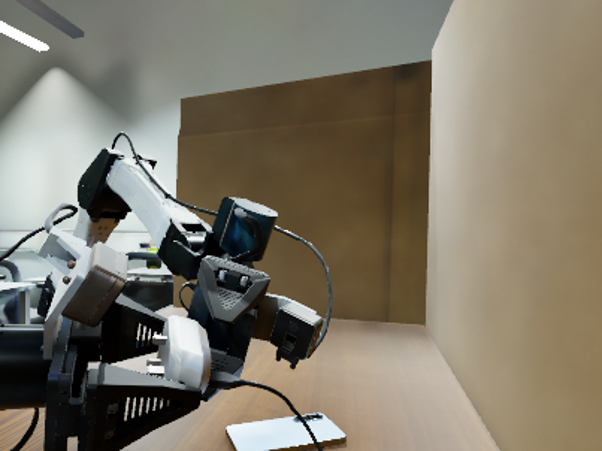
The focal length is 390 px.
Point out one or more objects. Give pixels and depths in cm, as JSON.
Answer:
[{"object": "white charger adapter", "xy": [178, 353], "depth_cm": 27.6}, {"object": "phone", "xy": [259, 433], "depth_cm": 51.0}]

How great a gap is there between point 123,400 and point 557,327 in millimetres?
387

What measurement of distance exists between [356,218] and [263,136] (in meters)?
0.395

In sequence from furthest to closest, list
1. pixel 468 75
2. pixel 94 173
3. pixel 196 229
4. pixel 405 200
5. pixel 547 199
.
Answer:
pixel 405 200 → pixel 468 75 → pixel 94 173 → pixel 196 229 → pixel 547 199

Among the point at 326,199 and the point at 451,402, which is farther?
the point at 326,199

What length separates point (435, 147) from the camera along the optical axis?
1120mm

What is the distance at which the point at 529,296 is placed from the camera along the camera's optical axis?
47.6 cm

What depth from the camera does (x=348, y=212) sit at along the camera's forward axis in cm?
123.3

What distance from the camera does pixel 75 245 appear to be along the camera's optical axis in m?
0.246

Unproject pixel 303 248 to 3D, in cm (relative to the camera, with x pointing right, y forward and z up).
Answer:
(0.1, 124.8, -7.2)

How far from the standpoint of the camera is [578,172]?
0.382 meters

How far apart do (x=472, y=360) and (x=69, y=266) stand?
2.126ft

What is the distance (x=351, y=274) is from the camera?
4.019 ft

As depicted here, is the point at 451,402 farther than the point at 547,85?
Yes

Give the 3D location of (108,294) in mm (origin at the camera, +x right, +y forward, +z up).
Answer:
(-120, 228, -43)

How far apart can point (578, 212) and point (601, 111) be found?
0.083 metres

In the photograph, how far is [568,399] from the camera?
1.266ft

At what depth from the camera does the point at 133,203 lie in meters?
0.570
